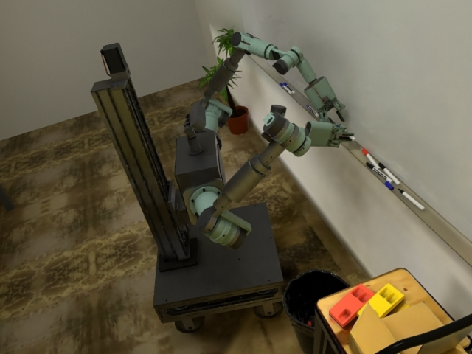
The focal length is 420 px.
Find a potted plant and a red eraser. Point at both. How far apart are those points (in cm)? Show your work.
Potted plant: pixel (234, 121), depth ≈ 341.2 cm
Red eraser: pixel (344, 305), depth ≈ 119.0 cm
Difference in the image plane ≈ 88.3 cm
Depth difference = 341.2 − 119.0 = 222.2 cm
Distance = √(difference in the image plane² + depth difference²) = √(88.3² + 222.2²) = 239.1 cm
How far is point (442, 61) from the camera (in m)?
1.088
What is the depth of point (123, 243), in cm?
271.4
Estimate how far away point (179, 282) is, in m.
1.887
